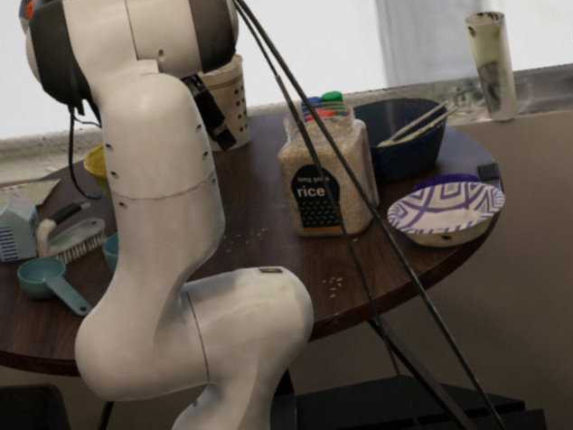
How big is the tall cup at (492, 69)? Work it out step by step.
Real span ≈ 17.8 cm
Edges: (483, 11), (501, 119)
Span in pixels = √((501 − 483)² + (119 − 11)²) = 109 px
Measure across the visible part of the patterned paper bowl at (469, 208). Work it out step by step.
Real span ≈ 14.0 cm
Edges: (393, 225), (504, 203)
Span in pixels = √((504 − 393)² + (225 − 203)²) = 113 px
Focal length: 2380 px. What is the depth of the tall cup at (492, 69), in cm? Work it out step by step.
Depth = focal length × real span / span in pixels = 2380 × 17.8 / 109 = 388.7 cm
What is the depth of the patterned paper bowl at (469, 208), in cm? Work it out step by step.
Depth = focal length × real span / span in pixels = 2380 × 14.0 / 113 = 294.9 cm
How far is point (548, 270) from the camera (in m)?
3.977
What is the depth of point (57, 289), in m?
2.977
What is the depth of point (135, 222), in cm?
242.0
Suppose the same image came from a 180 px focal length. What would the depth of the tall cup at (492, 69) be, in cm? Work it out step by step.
Depth = focal length × real span / span in pixels = 180 × 17.8 / 109 = 29.4 cm
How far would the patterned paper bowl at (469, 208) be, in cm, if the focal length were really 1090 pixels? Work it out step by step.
Depth = focal length × real span / span in pixels = 1090 × 14.0 / 113 = 135.0 cm
